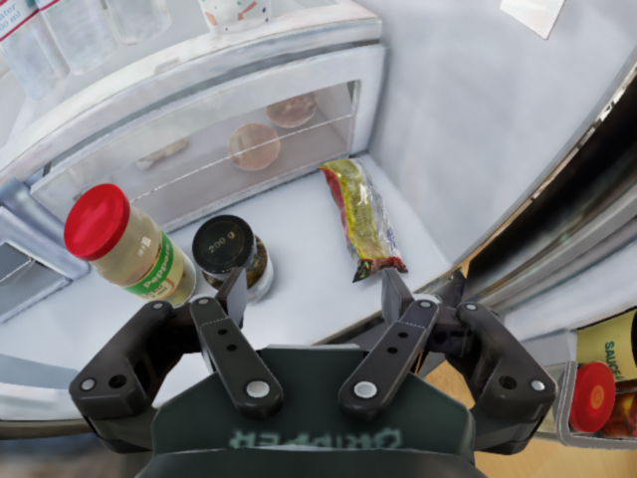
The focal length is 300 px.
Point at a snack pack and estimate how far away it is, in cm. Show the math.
Position in the image: (352, 204)
Edge pixels: (342, 225), (386, 211)
Apparent size = sqrt((386 - 342)**2 + (225 - 211)**2) = 46 px
Physical size ~ 5.3 cm
Depth = focal length * physical size / apparent size = 300 * 5.3 / 46 = 34.6 cm
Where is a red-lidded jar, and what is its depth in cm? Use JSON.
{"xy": [139, 250], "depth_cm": 21.3}
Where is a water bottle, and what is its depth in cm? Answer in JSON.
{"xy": [91, 40], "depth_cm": 19.0}
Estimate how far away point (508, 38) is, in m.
0.14
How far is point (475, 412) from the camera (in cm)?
6.5
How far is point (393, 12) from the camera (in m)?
0.22
